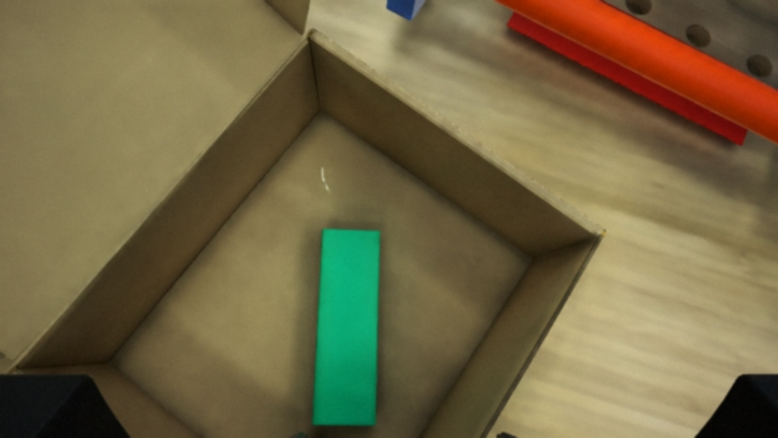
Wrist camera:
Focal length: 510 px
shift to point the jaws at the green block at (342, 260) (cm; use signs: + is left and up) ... (+3, +0)
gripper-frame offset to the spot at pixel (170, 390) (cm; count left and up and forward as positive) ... (+11, -5, +7)
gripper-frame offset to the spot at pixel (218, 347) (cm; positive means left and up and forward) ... (+9, -4, +8)
